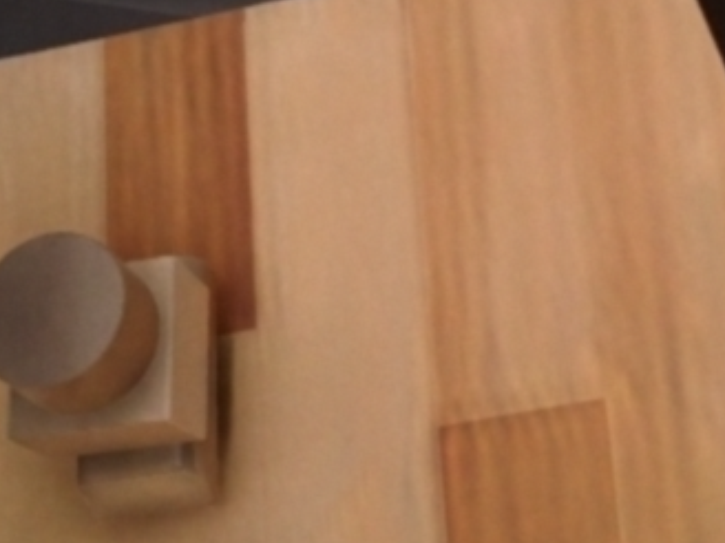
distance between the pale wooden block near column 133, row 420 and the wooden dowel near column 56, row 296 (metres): 0.024
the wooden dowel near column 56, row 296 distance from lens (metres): 0.380
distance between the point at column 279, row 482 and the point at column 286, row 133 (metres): 0.066
